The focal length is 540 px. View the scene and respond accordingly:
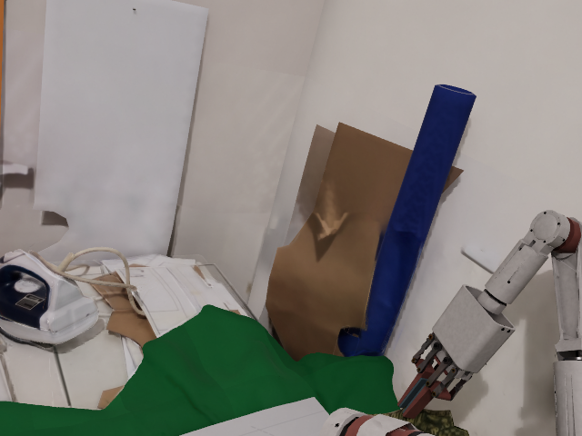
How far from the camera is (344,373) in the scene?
102.3 cm

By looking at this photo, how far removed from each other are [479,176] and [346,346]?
0.418 meters

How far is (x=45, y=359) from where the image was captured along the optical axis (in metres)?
0.923

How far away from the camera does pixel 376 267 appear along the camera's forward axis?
102.8cm

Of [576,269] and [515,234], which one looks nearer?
[576,269]

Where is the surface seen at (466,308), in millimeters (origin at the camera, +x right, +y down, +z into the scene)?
(234, 121, 727)

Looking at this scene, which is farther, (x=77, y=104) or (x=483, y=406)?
(x=77, y=104)

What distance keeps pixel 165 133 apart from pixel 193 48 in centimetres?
19.5

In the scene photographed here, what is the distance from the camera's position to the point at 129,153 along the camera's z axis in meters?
1.199

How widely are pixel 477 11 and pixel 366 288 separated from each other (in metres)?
0.541

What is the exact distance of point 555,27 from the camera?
2.726ft

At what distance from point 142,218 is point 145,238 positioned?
0.055 meters

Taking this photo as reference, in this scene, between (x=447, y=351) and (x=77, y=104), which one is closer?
(x=447, y=351)

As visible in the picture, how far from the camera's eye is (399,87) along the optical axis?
1.104m

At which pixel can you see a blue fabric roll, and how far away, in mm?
(420, 181), 922 mm

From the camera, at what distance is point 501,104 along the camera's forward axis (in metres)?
0.910

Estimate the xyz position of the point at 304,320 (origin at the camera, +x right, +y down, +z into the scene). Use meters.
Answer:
(0.030, 0.230, 1.221)

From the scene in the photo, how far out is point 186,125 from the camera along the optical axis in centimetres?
124.2
